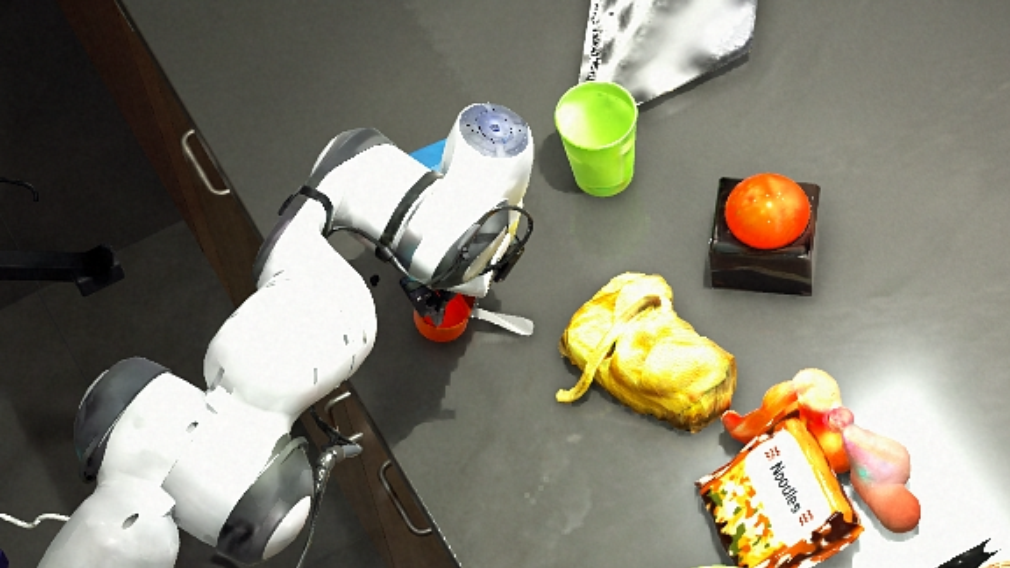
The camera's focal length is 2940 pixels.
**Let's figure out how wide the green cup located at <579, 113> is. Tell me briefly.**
Probably around 8 centimetres.

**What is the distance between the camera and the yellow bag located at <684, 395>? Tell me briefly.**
About 302 centimetres.

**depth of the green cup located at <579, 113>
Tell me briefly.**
It's 318 centimetres away.

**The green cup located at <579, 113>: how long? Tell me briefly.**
Best guess, 13 centimetres.

